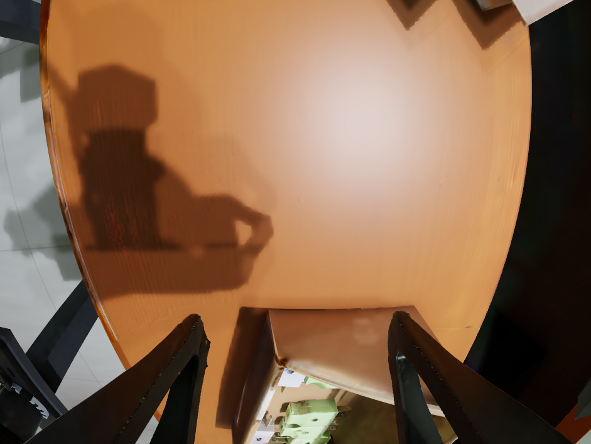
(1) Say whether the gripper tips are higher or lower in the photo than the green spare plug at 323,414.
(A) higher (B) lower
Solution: (A) higher
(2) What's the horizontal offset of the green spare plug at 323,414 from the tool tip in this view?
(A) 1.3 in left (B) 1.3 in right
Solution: (B) 1.3 in right
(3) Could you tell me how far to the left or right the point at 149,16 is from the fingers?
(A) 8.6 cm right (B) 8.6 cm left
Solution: (B) 8.6 cm left
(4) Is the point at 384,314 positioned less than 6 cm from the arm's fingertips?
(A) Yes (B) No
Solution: (B) No
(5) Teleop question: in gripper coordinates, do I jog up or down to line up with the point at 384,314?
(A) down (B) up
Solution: (A) down
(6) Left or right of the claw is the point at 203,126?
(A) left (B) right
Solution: (A) left
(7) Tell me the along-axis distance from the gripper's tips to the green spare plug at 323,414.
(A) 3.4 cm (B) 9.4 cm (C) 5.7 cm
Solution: (A) 3.4 cm
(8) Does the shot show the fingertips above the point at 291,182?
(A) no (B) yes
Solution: (A) no
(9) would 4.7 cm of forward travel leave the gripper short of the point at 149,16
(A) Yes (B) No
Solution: (A) Yes
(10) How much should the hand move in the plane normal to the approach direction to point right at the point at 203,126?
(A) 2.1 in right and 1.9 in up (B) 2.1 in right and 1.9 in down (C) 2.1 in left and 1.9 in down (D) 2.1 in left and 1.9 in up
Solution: (D) 2.1 in left and 1.9 in up
